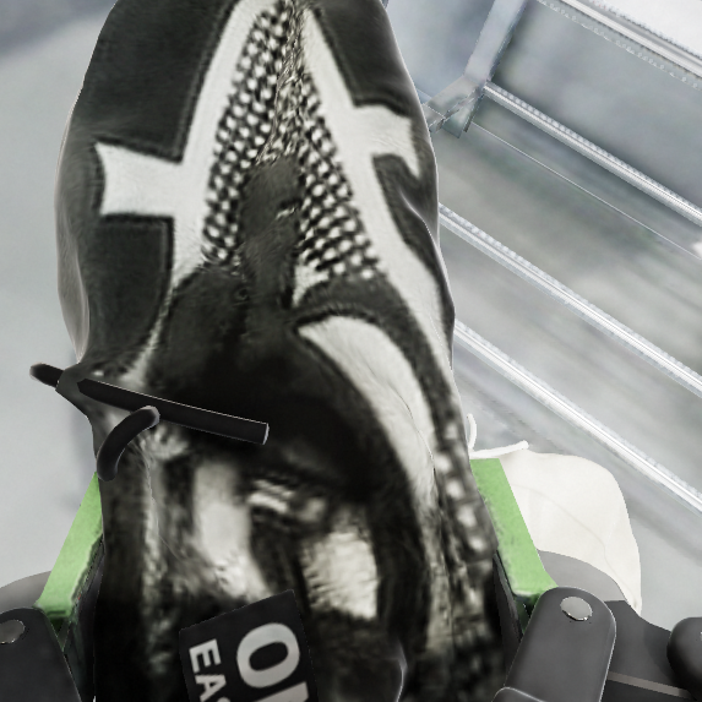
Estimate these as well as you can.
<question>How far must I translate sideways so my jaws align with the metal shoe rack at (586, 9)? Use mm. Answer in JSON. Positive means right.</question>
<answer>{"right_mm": 93}</answer>
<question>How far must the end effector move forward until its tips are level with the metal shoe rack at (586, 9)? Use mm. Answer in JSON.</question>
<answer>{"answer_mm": 107}</answer>
